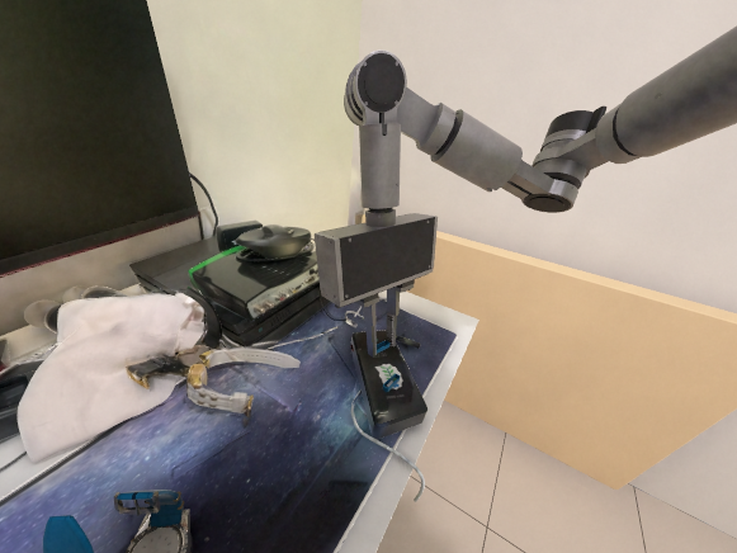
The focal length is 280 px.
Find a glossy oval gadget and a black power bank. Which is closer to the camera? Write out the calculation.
Glossy oval gadget: pixel (270, 240), depth: about 48.8 cm
Black power bank: pixel (384, 414), depth: about 35.3 cm
Compare the depths: 35.3 < 48.8
Closer to the camera: black power bank
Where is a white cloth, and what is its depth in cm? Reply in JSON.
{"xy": [93, 336], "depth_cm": 38.2}
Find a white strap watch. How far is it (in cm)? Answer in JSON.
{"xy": [202, 397], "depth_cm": 35.4}
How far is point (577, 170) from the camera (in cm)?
35.9
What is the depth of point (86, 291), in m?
0.479
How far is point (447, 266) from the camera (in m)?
1.003
